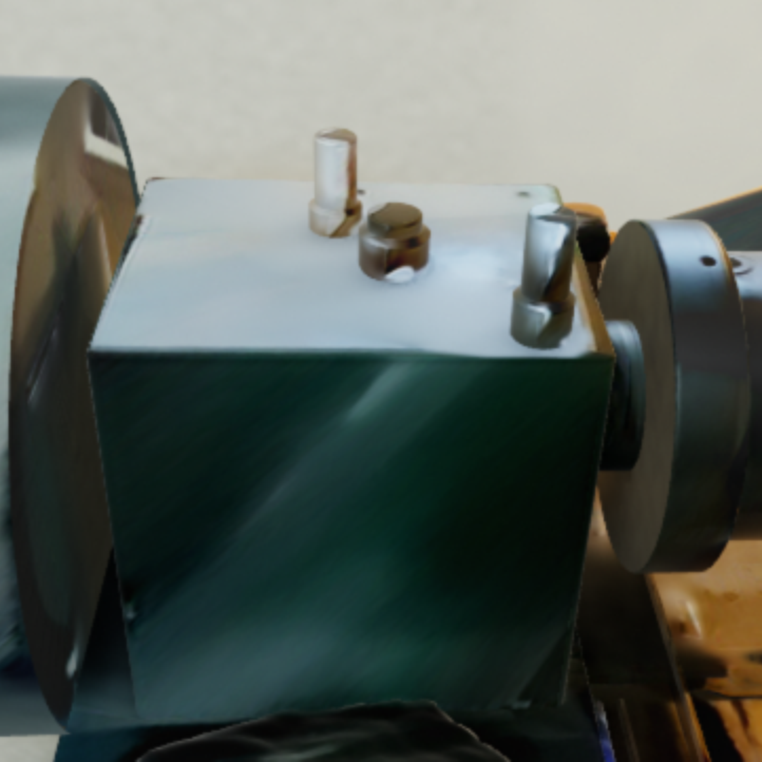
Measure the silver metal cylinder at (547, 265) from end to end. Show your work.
Real size ≈ 6.4 cm
Edge pixels: (538, 348), (555, 205)
Size in the image = √((555 - 538)² + (348 - 205)²) = 144 px
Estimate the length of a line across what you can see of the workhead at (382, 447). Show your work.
Real size ≈ 27.4 cm
Edge pixels: (99, 447), (641, 447)
Size in the image = 641 - 99 = 542 px
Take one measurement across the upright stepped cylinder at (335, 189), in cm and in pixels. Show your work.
Real size ≈ 5.6 cm
Edge pixels: (335, 127), (335, 237)
Size in the image = 237 - 127 = 110 px
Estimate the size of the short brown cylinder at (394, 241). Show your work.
Real size ≈ 3.9 cm
Edge pixels: (394, 203), (394, 282)
Size in the image = 282 - 203 = 79 px
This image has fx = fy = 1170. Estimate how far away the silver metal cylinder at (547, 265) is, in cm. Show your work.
Depth = focal length × real size / size in the image = 1170 × 6.4 / 144 = 52.0 cm
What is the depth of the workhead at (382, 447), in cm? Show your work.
Depth = focal length × real size / size in the image = 1170 × 27.4 / 542 = 59.1 cm
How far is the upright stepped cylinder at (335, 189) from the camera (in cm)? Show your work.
Depth = focal length × real size / size in the image = 1170 × 5.6 / 110 = 59.6 cm
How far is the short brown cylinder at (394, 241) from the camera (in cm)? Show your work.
Depth = focal length × real size / size in the image = 1170 × 3.9 / 79 = 57.8 cm
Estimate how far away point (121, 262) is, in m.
0.57
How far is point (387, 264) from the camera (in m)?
0.56
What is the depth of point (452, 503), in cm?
55.9
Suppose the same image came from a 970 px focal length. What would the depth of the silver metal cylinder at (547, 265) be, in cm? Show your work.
Depth = focal length × real size / size in the image = 970 × 6.4 / 144 = 43.1 cm
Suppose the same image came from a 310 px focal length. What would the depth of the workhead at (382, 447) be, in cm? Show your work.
Depth = focal length × real size / size in the image = 310 × 27.4 / 542 = 15.7 cm
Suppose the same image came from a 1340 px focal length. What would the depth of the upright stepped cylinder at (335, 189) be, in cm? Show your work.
Depth = focal length × real size / size in the image = 1340 × 5.6 / 110 = 68.2 cm
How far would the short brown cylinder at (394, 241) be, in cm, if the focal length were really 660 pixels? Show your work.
Depth = focal length × real size / size in the image = 660 × 3.9 / 79 = 32.6 cm
